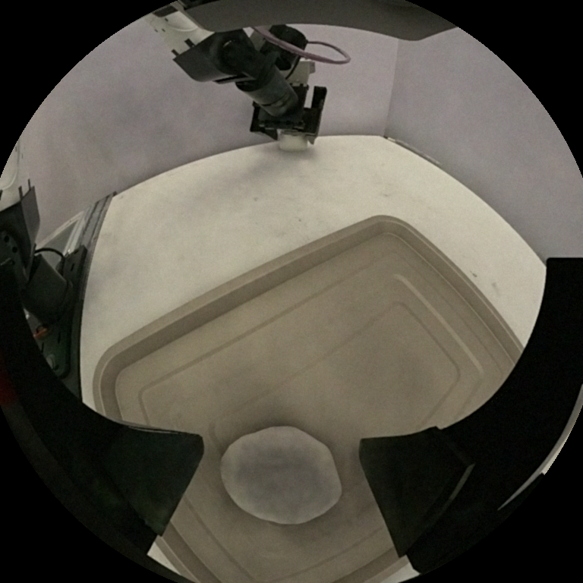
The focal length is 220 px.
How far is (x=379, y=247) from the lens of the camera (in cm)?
20.5

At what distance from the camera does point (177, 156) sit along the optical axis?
1.128ft

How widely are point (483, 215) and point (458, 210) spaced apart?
8.2 centimetres

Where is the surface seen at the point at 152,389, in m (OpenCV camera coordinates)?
(-0.101, 0.072, 0.124)

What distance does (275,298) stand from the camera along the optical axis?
0.17m

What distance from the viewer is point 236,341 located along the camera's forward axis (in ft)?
0.49

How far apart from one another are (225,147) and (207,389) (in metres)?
0.46

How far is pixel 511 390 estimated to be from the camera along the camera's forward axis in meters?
0.02

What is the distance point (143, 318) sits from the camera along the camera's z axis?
0.520ft

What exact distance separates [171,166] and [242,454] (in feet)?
1.62

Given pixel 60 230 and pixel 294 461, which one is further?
pixel 60 230

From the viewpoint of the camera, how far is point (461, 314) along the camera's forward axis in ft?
0.53

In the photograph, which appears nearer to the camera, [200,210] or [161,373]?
[161,373]

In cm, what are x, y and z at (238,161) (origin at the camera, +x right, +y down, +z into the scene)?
(-9.6, -23.6, 33.4)

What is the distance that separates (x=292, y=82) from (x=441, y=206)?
12.62 inches

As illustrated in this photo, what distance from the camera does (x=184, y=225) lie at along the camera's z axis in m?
0.23

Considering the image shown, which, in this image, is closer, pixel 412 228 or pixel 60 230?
pixel 412 228
